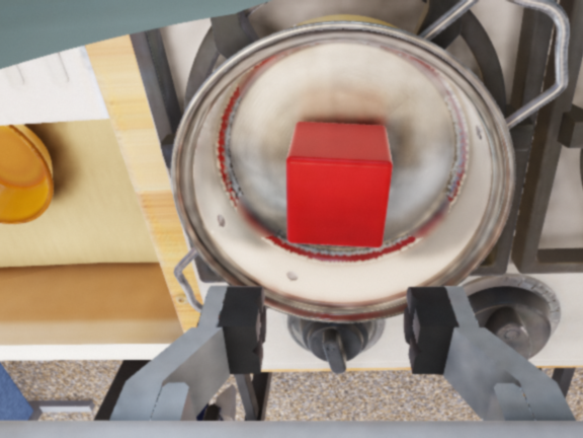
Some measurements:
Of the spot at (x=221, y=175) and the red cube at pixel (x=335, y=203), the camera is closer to the red cube at pixel (x=335, y=203).
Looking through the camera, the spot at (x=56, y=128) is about 306 millimeters away.
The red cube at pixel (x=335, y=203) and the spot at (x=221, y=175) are 49 millimeters apart.
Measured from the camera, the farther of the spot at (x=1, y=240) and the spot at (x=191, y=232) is the spot at (x=1, y=240).
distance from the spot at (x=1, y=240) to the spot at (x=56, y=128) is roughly 114 millimeters
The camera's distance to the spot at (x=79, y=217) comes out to 343 millimeters.
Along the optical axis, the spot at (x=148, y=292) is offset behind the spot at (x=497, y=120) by 215 millimeters.
